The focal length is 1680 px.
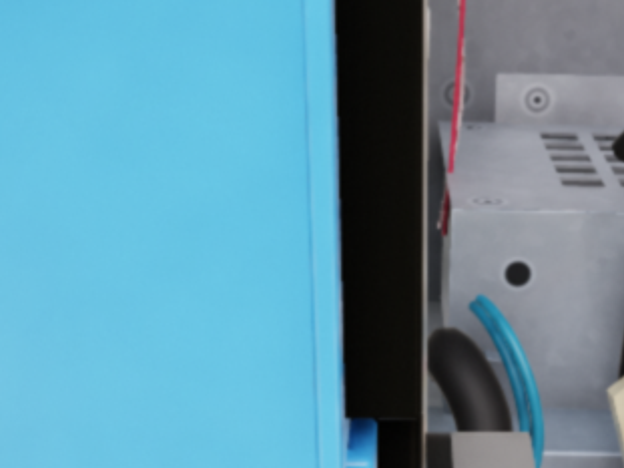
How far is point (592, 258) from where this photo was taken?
33.3cm

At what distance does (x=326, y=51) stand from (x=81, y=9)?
1.1 cm

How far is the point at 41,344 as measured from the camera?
0.081 m

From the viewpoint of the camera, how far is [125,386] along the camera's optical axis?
0.266 ft

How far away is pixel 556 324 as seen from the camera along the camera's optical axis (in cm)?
33.7

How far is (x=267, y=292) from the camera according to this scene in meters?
0.079

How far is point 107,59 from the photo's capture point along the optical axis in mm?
75

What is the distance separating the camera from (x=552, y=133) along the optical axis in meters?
0.408

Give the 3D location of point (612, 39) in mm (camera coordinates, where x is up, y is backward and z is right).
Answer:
(48, -413, 74)

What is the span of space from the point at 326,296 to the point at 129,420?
0.039ft

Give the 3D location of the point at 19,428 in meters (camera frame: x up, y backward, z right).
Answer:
(-0.009, -0.082, -0.014)

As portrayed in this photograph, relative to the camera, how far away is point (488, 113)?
0.419m

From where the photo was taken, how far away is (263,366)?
80 mm

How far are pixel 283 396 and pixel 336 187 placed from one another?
0.036 ft

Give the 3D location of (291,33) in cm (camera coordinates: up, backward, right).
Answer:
(0.9, -7.5, -0.1)
